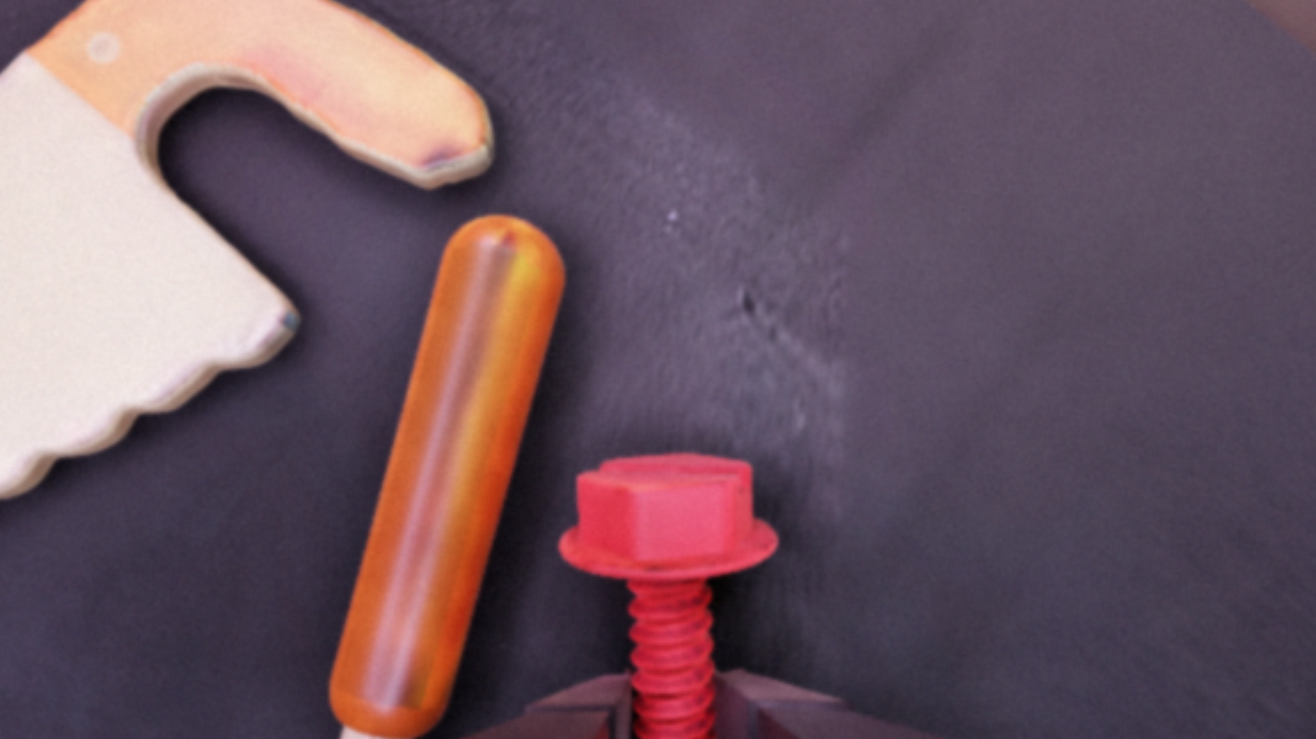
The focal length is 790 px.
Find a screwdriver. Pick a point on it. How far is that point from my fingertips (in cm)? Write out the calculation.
Where the fingertips would meet: pixel (670, 684), depth ~ 13.8 cm
Screwdriver: pixel (401, 630), depth ~ 12.1 cm
Ahead = object depth - fingertip depth = 12.1 - 13.8 = -1.7 cm
Right of the fingertips ~ -4.2 cm
Down from the fingertips ~ -1.3 cm
Total distance = sqrt(ahead**2 + right**2 + down**2) = sqrt((-1.7)**2 + (-4.2)**2 + (-1.3)**2) = 4.7 cm
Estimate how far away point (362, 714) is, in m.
0.12
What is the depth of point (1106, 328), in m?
0.15
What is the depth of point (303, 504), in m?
0.14
